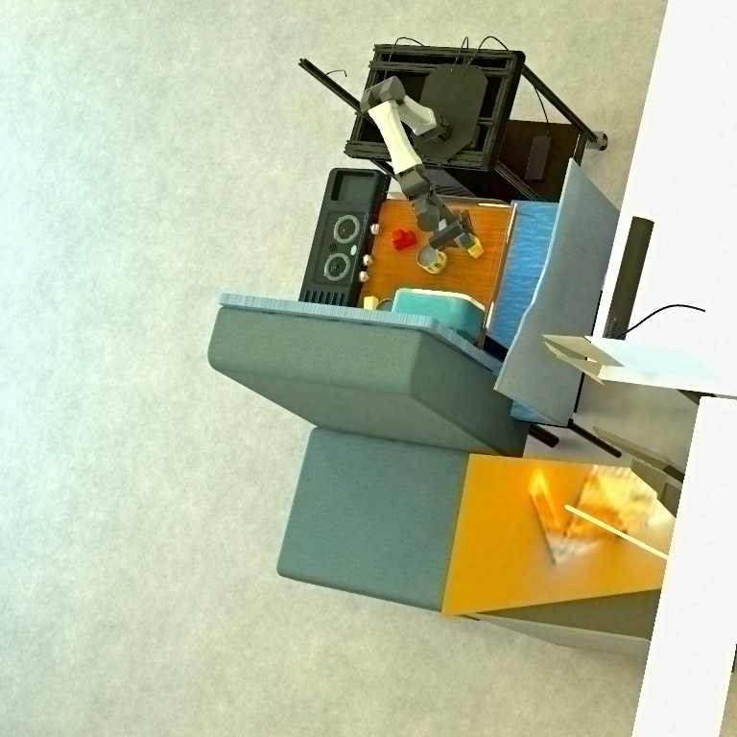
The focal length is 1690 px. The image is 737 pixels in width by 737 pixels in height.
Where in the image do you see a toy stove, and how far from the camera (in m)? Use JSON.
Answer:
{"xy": [360, 201], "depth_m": 4.808}

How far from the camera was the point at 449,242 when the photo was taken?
447.3 cm

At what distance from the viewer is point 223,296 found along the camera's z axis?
4574 mm

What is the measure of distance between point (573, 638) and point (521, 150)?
1.563 m

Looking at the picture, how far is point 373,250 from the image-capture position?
4.751m

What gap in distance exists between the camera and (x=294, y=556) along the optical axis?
16.175 ft

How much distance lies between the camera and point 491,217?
4.586m

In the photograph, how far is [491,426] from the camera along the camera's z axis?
460.8 cm

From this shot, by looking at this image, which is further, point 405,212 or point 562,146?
point 562,146

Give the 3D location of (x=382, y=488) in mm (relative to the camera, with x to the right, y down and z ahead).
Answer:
(40, 345, 4842)

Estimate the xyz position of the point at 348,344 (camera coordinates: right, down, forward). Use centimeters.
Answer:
(-5.0, -6.0, 433.9)

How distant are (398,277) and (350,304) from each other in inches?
6.02

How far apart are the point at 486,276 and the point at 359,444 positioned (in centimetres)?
69.3

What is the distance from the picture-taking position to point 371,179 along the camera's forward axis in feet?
15.773

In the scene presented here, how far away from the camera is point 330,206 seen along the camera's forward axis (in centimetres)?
481.5

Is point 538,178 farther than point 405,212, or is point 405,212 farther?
point 538,178

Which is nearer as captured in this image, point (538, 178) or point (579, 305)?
point (579, 305)

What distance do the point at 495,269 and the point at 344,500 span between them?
849 mm
